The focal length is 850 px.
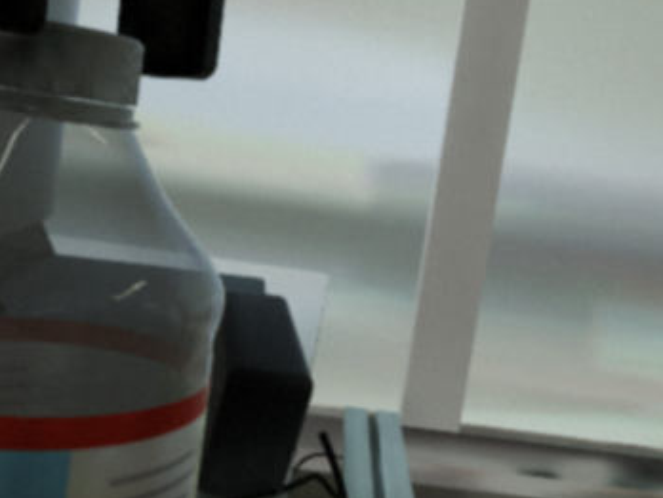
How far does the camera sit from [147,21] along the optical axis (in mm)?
184

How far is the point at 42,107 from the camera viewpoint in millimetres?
147

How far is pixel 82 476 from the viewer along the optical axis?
139 millimetres

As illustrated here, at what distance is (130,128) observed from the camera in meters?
0.157

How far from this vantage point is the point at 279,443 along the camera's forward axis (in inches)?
16.86

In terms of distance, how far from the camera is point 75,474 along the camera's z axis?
139 millimetres

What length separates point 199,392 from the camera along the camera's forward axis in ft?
0.519

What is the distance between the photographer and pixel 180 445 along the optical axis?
15.4 centimetres

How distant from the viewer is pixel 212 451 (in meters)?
0.425
